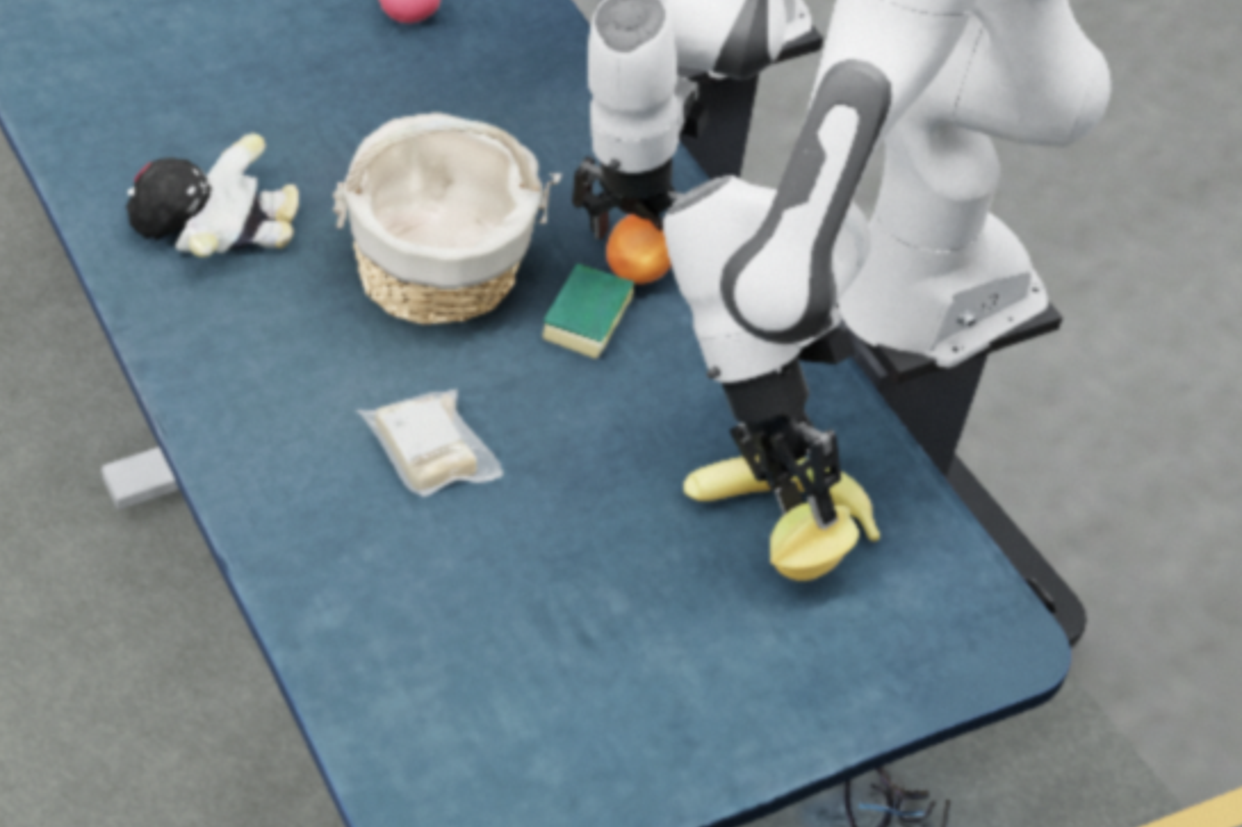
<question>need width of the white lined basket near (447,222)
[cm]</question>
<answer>21 cm</answer>
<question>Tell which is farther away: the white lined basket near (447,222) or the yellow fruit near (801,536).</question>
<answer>the white lined basket</answer>
